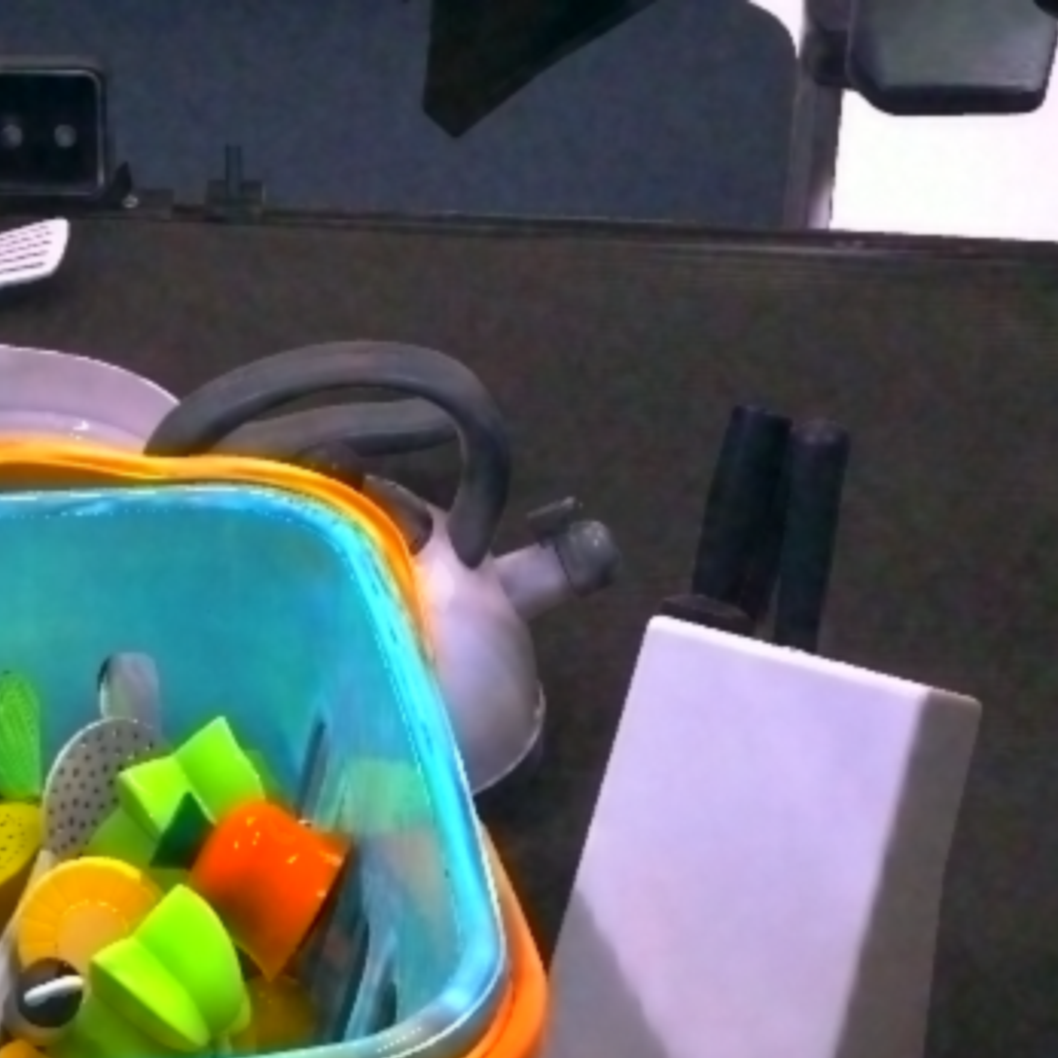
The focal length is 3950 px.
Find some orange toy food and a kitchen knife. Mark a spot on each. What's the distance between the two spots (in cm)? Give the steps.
Orange toy food: at (306, 864), depth ≈ 92.1 cm
Kitchen knife: at (821, 443), depth ≈ 91.8 cm
Offset across the image ≈ 15.5 cm
Depth offset = 92.1 - 91.8 = 0.3 cm
Total distance = √(offset across the image² + depth offset²) = √(15.5² + 0.3²) = 15.5 cm
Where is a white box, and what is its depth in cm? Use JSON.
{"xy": [724, 1013], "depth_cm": 91.5}
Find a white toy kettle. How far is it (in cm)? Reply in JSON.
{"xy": [538, 580], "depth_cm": 109.3}
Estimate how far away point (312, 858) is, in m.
0.92
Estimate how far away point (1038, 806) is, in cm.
111.2
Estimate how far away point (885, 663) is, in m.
1.17
